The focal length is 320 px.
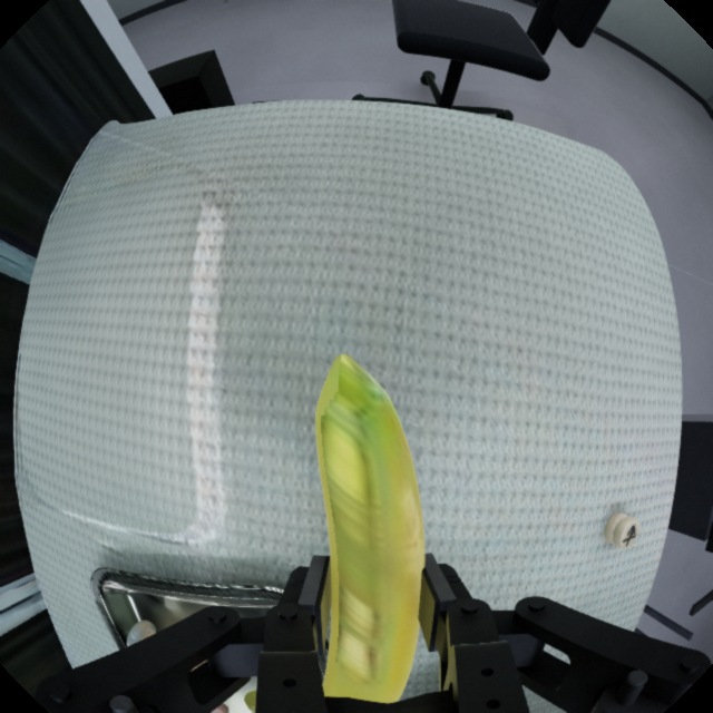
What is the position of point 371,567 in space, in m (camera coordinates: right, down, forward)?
(0.005, 0.065, 0.086)

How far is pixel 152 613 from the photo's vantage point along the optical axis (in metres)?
0.16

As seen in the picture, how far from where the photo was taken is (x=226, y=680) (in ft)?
0.16

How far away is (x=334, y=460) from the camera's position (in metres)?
0.10

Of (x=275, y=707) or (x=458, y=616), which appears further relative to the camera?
(x=458, y=616)

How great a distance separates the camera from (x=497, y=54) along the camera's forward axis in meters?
0.52

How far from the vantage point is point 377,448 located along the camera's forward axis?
9.4cm

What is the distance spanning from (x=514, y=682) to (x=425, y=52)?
1.01 m

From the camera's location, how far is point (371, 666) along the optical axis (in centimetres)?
7.9

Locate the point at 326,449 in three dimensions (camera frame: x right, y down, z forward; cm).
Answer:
(-0.9, 2.9, 9.8)

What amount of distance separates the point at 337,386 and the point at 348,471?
0.03m

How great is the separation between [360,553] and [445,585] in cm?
2.9

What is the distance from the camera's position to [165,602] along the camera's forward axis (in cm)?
16.4

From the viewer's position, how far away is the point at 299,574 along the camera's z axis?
3.79 inches

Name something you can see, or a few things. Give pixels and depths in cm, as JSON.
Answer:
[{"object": "yellow banana", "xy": [353, 426], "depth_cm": 9.6}]

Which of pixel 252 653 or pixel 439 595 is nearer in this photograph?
pixel 252 653

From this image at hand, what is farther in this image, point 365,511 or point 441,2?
point 441,2

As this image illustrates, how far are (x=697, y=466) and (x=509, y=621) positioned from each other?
0.39 m
